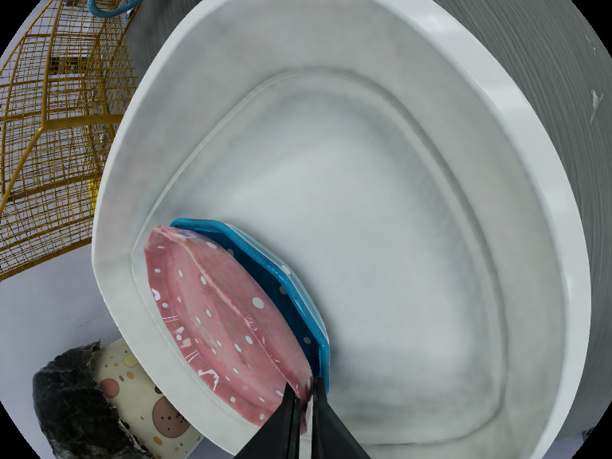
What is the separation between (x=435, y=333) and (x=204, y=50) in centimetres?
18.0

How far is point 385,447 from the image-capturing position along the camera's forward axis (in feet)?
0.422

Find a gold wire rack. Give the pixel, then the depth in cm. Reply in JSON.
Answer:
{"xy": [103, 120], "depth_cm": 10.2}

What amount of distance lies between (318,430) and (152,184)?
0.549 ft

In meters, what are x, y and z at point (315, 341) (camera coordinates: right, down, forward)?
(0.006, 0.079, 0.158)

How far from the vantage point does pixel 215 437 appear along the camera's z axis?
0.687 feet

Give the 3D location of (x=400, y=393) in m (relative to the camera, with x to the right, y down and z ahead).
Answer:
(0.073, 0.127, 0.148)

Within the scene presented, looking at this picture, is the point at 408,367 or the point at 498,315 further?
the point at 408,367

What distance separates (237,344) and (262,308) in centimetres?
6.9

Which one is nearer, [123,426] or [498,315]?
[498,315]

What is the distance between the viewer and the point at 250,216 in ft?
0.530

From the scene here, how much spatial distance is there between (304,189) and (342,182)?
0.024 meters

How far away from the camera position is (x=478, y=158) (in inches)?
1.82

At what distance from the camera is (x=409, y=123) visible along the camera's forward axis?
7.5 cm

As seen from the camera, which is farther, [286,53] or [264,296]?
[264,296]

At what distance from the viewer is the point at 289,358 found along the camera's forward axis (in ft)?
0.354

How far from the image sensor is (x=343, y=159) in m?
0.122

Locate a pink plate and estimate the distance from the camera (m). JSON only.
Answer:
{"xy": [233, 358], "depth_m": 0.171}

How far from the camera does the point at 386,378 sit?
0.150 meters
